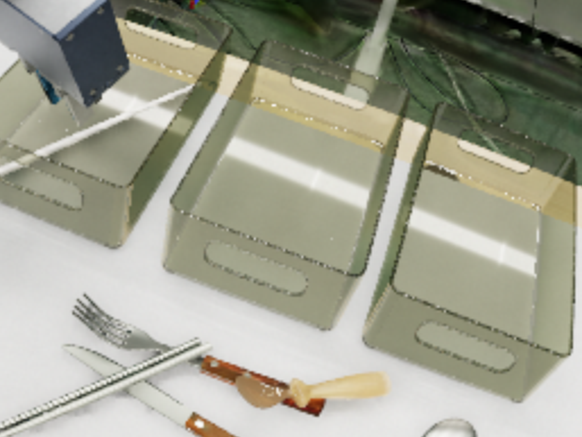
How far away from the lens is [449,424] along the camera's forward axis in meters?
0.552

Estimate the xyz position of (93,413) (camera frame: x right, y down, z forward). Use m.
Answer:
(-0.137, 0.139, 0.503)

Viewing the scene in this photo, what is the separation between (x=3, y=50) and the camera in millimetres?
738

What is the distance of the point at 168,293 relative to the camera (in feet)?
1.933

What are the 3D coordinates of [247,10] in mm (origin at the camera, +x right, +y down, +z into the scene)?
(-118, -588, 2051)

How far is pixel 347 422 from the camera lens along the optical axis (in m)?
0.549

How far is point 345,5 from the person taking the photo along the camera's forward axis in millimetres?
2168

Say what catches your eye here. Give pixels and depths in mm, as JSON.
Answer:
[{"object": "wooden handled knife", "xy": [166, 404], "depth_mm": 517}, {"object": "tan utensil", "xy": [304, 392], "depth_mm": 532}, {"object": "wooden handled fork", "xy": [130, 340], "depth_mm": 547}, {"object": "smoky clear bin", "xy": [304, 157], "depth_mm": 730}]

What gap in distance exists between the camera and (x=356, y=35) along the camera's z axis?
81.85 inches

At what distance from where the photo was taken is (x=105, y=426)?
0.498 meters

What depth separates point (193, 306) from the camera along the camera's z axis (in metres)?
0.587
